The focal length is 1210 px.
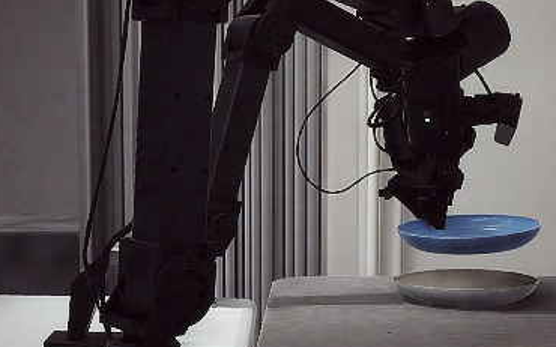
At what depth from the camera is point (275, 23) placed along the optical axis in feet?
5.367

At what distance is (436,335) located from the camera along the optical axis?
1407 mm

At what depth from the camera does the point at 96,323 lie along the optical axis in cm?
146.1

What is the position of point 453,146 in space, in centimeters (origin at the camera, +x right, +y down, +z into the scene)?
(17.6, -2.7, 121.9)

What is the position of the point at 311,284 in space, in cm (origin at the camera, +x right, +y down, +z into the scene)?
(5.0, 16.6, 181.0)

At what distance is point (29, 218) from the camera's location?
11.095 ft

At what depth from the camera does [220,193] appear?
1.626 m

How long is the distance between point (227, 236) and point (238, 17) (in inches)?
12.16

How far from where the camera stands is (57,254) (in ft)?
9.957

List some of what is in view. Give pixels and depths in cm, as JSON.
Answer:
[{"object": "white plate", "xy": [486, 281], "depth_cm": 174.8}, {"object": "blue plate", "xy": [445, 241], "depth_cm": 157.2}]

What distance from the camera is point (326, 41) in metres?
1.727

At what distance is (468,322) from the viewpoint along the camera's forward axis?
1493 mm

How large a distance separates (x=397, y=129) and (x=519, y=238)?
0.914 ft

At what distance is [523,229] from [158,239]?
81.5cm

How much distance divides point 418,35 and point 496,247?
0.492 m
